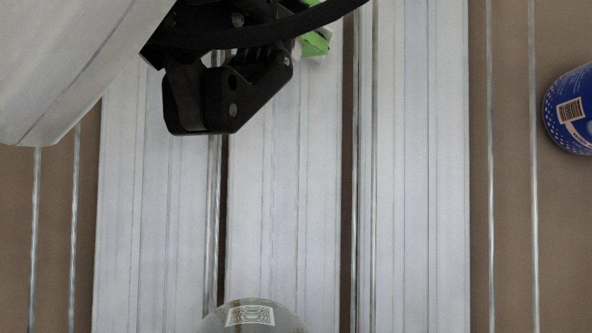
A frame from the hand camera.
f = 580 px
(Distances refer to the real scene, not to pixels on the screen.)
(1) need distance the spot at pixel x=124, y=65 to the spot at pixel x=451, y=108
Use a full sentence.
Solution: The actual distance between the spot at pixel x=124, y=65 and the spot at pixel x=451, y=108 is close to 27.2 centimeters.
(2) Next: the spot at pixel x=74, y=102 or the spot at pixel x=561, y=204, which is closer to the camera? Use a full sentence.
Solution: In the comparison between the spot at pixel x=74, y=102 and the spot at pixel x=561, y=204, the closer to the camera is the spot at pixel x=74, y=102.
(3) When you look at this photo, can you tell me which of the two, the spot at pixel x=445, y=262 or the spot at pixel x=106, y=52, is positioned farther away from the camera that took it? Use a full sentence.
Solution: Between the spot at pixel x=445, y=262 and the spot at pixel x=106, y=52, the more distant from the lens is the spot at pixel x=445, y=262.
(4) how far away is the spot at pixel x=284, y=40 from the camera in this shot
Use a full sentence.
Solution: The spot at pixel x=284, y=40 appears at a camera distance of 25.3 centimeters.
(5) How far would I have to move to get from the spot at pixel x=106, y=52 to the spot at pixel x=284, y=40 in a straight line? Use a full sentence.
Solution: The actual distance between the spot at pixel x=106, y=52 and the spot at pixel x=284, y=40 is close to 16.5 centimeters.
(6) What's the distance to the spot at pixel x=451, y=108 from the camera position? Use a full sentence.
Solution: The camera's distance to the spot at pixel x=451, y=108 comes out to 34.2 centimeters.
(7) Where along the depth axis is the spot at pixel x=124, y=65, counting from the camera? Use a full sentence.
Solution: The scene depth at the spot at pixel x=124, y=65 is 10.0 centimeters.
